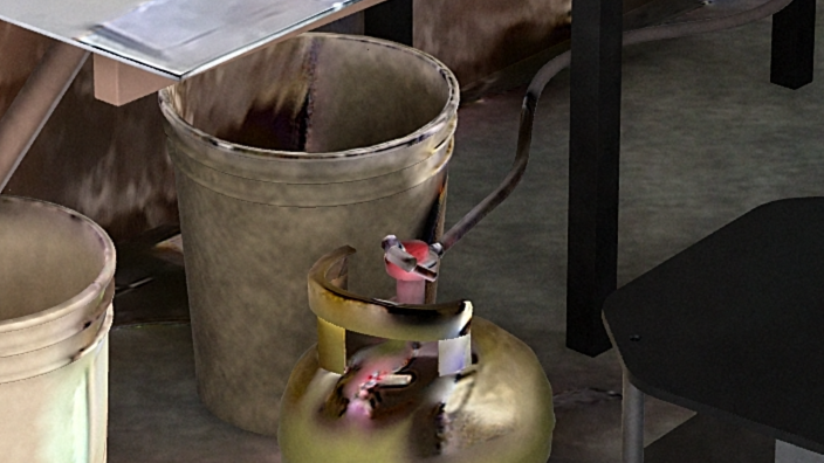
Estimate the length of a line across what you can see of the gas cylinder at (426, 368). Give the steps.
Real size ≈ 24.4 cm
Opposite edges: (292, 368), (542, 368)
Size in pixels = 542 - 292 = 250 px
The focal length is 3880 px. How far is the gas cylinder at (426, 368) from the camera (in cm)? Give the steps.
Distance from the camera = focal length × real size / size in pixels = 3880 × 24.4 / 250 = 378.7 cm
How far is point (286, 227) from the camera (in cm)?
394.0
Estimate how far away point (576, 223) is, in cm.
416.6
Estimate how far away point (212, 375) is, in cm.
408.3
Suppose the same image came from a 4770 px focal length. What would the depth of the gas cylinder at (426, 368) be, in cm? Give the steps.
Distance from the camera = focal length × real size / size in pixels = 4770 × 24.4 / 250 = 465.6 cm
